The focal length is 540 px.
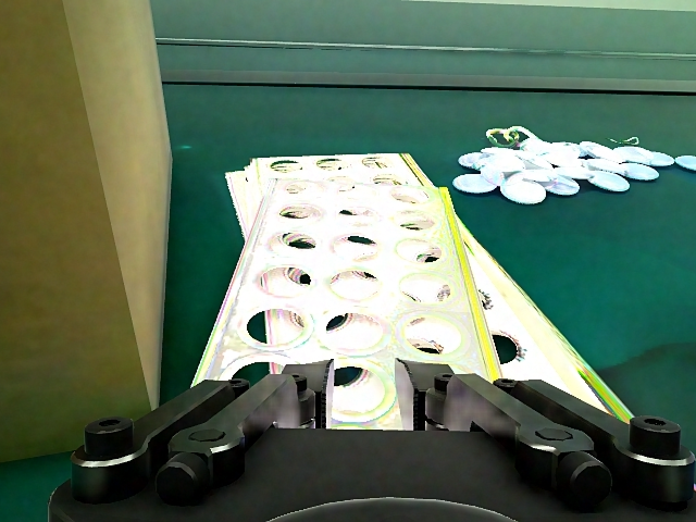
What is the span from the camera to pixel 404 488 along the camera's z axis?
78mm

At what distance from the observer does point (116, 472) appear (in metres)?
0.073

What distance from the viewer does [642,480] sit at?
73mm

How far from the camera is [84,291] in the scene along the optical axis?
16.1cm

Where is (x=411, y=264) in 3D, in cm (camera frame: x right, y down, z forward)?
(3.3, 0.2, 28.4)

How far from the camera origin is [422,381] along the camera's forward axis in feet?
0.457

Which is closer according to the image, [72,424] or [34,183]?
[34,183]

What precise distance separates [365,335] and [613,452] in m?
0.165

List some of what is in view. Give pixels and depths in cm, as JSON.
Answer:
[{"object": "white holed sheet", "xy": [221, 355], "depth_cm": 21.9}]

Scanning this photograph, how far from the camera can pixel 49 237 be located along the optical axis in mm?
150

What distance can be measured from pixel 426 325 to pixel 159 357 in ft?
0.384

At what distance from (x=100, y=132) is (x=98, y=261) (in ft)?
0.120

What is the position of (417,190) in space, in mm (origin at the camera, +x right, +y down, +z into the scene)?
(47, -48, 371)

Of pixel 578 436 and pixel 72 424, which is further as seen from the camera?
pixel 72 424

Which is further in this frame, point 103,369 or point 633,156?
point 633,156

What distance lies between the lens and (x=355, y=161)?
1.355ft

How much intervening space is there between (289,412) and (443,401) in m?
0.034

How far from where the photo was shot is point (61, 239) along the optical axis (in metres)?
0.151
